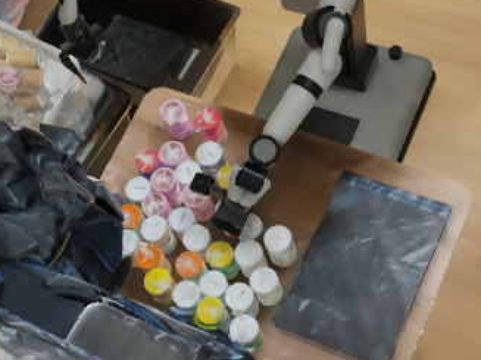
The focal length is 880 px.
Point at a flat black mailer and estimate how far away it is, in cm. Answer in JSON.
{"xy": [375, 263], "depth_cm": 193.1}
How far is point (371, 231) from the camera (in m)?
1.96
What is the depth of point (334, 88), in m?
2.76
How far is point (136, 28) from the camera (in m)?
3.30
